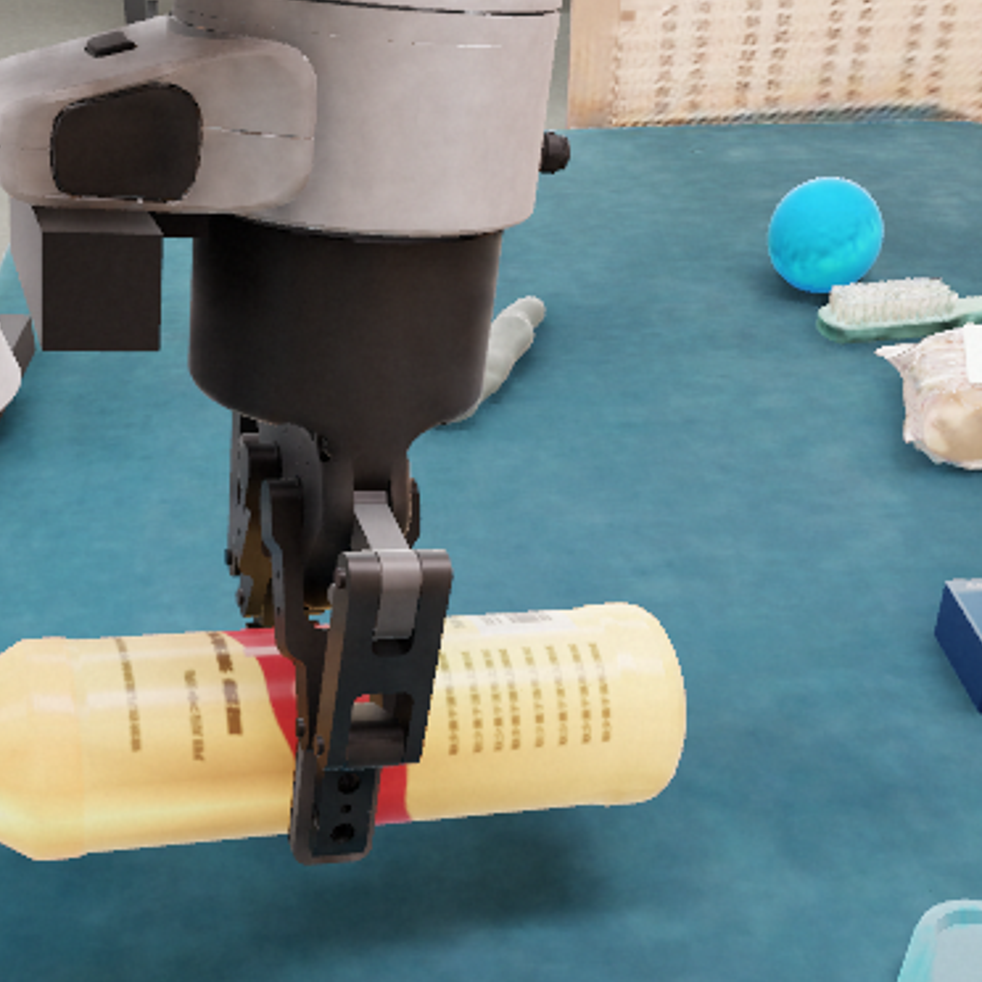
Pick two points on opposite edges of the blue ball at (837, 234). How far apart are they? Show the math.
Actual size ~ 6.1 cm
Edge pixels: (768, 234), (883, 234)
Apparent size = 883 - 768 = 115 px
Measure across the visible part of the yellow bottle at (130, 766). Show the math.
Actual size ~ 5.6 cm
Edge pixels: (124, 636), (134, 846)
Apparent size = sqrt((134 - 124)**2 + (846 - 636)**2) = 210 px
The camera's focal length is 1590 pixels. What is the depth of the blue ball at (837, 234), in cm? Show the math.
Depth = focal length * actual size / apparent size = 1590 * 6.1 / 115 = 84.3 cm
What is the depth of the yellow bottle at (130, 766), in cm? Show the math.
Depth = focal length * actual size / apparent size = 1590 * 5.6 / 210 = 42.4 cm
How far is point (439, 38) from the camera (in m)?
0.329
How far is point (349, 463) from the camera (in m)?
0.375
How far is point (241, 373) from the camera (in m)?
0.373
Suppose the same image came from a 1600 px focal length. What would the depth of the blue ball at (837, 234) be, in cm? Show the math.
Depth = focal length * actual size / apparent size = 1600 * 6.1 / 115 = 84.9 cm
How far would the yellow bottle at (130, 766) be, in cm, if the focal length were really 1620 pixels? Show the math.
Depth = focal length * actual size / apparent size = 1620 * 5.6 / 210 = 43.2 cm
